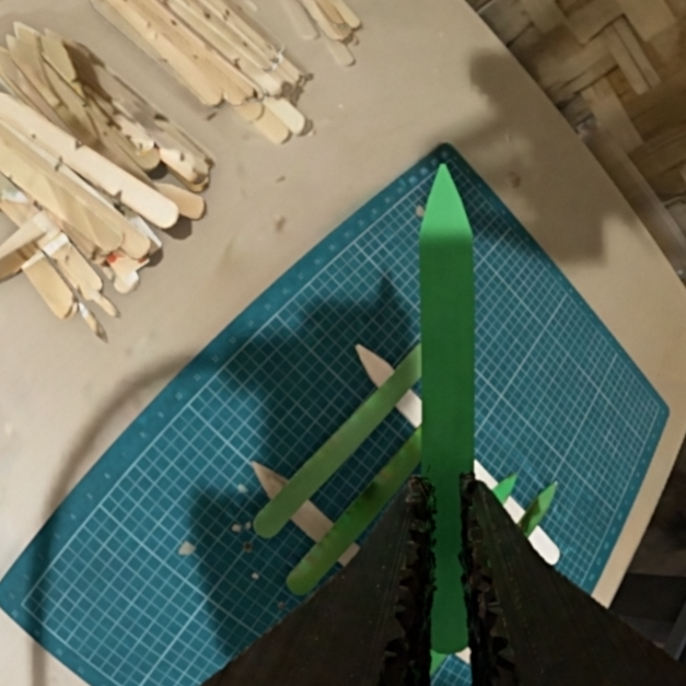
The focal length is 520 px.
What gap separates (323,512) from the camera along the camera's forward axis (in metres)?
0.19

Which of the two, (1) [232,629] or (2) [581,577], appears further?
(2) [581,577]

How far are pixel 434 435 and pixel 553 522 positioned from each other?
0.564ft

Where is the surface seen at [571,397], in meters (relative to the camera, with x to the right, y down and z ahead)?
(0.119, 0.030, 0.252)

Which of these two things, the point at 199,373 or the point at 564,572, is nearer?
the point at 199,373

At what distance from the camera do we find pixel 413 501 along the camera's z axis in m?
0.08

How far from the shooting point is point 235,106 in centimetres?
22.3

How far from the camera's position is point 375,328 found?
0.22 meters

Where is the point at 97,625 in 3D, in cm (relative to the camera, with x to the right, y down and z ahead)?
(-9.3, 9.7, 15.4)

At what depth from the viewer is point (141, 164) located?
0.19 metres

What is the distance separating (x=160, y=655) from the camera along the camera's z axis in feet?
0.52

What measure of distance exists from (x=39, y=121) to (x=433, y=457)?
0.617ft

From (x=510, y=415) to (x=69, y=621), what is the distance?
20.9 cm

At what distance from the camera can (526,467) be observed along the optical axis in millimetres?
232

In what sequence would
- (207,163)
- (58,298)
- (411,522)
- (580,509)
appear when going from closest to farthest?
(411,522) → (58,298) → (207,163) → (580,509)

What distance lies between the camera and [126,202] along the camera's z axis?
17.6cm

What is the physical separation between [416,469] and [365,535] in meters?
0.04
